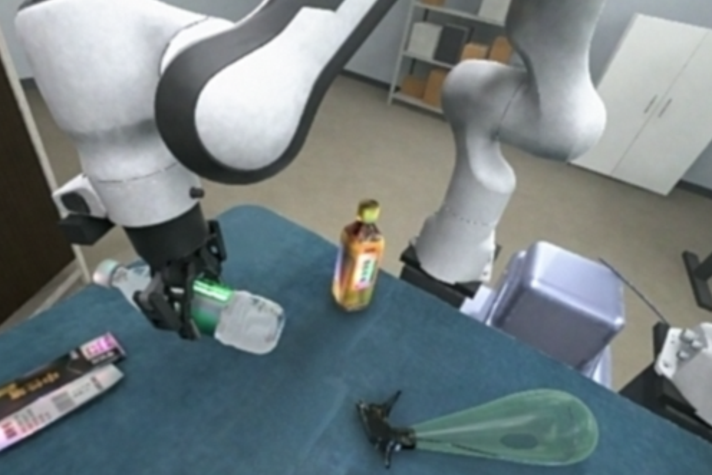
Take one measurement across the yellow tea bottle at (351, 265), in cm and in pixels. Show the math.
Physical span ≈ 7.1 cm
Edge pixels: (336, 263), (377, 269)
Span in the image = √((377 - 336)² + (269 - 263)²) = 41 px
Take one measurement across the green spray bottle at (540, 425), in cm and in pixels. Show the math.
Physical span ≈ 19.5 cm
Edge pixels: (441, 417), (598, 430)
Span in the image = √((598 - 441)² + (430 - 417)²) = 158 px
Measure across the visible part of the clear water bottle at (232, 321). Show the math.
Physical span ≈ 6.4 cm
Edge pixels: (225, 344), (243, 291)
Span in the image = √((243 - 225)² + (344 - 291)²) = 56 px
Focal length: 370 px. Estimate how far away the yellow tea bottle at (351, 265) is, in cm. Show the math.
Distance = focal length · physical span / span in the image = 370 · 7.1 / 41 = 64.1 cm
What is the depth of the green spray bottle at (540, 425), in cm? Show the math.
Distance = focal length · physical span / span in the image = 370 · 19.5 / 158 = 45.7 cm
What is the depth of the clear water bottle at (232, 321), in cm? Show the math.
Distance = focal length · physical span / span in the image = 370 · 6.4 / 56 = 42.3 cm
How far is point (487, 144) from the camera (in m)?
0.625
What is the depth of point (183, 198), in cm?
34.1
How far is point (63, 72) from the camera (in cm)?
25.5
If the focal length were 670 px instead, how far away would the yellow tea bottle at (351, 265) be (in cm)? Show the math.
Distance = focal length · physical span / span in the image = 670 · 7.1 / 41 = 116.0 cm
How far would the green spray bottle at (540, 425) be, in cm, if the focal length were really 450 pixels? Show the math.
Distance = focal length · physical span / span in the image = 450 · 19.5 / 158 = 55.5 cm
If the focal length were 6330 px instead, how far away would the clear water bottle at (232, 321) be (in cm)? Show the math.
Distance = focal length · physical span / span in the image = 6330 · 6.4 / 56 = 723.4 cm
